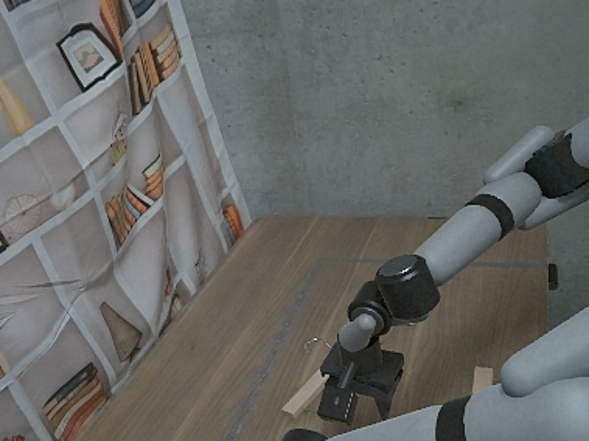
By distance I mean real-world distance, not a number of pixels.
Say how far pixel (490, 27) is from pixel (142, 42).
They're about 0.74 meters apart.
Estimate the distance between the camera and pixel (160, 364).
Roughly 1.17 meters from the viewpoint.
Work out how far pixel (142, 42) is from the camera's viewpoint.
1.28 meters.
